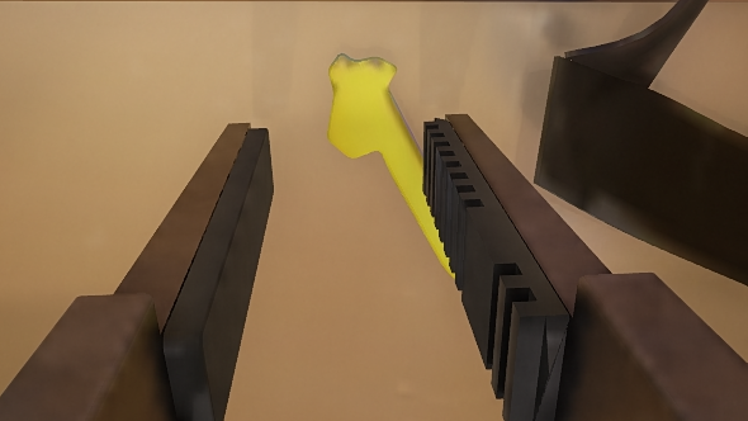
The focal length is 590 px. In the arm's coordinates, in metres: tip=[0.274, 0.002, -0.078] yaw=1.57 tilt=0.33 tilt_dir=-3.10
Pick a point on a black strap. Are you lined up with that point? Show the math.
Black strap: pixel (601, 117)
Going straight down, the gripper lands at: (348, 155)
Gap right in the picture ≈ 0.045 m
Gap up in the picture ≈ 0.005 m
Picture right, in the arm's axes = (cos(yaw), sin(yaw)) = (cos(1.57), sin(1.57)) = (0.001, 1.000)
Picture up, in the arm's axes = (-sin(yaw), cos(yaw)) = (-1.000, 0.001)
Move = gap right × picture right + gap up × picture up = 0.045 × (0.001, 1.000) + 0.005 × (-1.000, 0.001) = (-0.005, 0.045) m
Target = tip + move = (0.274, 0.002) + (-0.005, 0.045) = (0.269, 0.047) m
Length of the move = √((-0.005)² + 0.045²) = 0.045 m
Lined up (within 0.02 m)? 0.045 ≥ 0.02, so no
